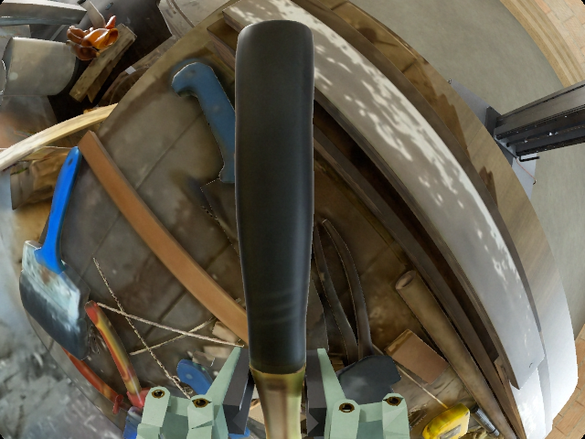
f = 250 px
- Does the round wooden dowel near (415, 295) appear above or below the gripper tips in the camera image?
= above
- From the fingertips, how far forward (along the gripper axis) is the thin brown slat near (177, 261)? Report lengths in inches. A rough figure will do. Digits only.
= 2
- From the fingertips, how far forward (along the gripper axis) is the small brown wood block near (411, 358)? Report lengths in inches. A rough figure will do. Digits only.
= 2
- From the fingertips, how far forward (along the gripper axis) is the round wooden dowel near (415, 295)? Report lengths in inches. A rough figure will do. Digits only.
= 2
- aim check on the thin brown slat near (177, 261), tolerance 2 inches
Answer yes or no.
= no
